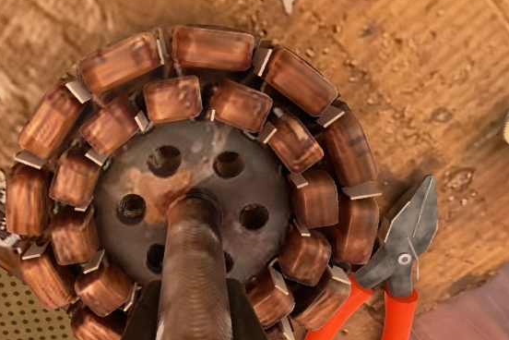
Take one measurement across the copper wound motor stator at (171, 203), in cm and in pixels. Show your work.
Actual span ≈ 12.4 cm
Edges: (40, 100), (325, 324)
Span in pixels = √((325 − 40)² + (324 − 100)²) = 362 px
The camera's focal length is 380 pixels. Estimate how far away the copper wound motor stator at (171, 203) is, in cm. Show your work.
Depth = focal length × actual span / span in pixels = 380 × 12.4 / 362 = 13.0 cm
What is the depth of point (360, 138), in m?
0.120
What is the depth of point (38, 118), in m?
0.116
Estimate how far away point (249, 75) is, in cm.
12.3
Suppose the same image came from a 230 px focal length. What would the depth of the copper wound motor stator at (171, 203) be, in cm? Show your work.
Depth = focal length × actual span / span in pixels = 230 × 12.4 / 362 = 7.9 cm
